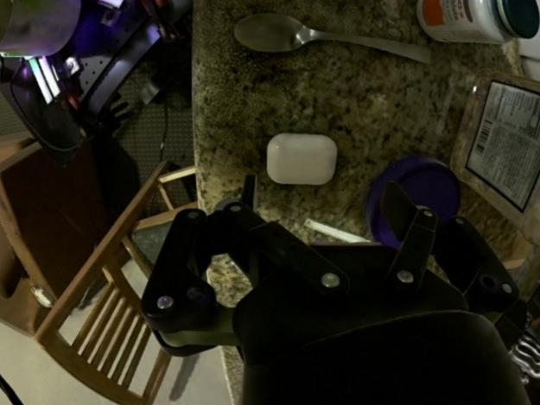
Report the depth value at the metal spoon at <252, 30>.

16.8 centimetres

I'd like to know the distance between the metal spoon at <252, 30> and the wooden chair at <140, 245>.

72.6 centimetres

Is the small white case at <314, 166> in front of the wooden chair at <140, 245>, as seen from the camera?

Yes

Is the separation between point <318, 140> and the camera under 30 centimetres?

Yes

